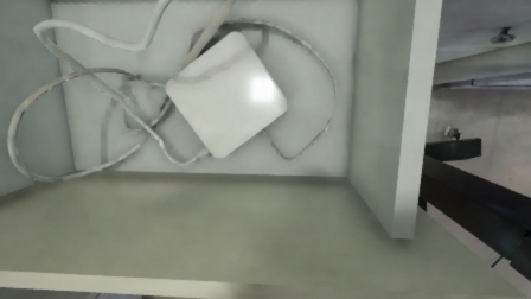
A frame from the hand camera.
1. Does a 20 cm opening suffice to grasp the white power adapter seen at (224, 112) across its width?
Yep
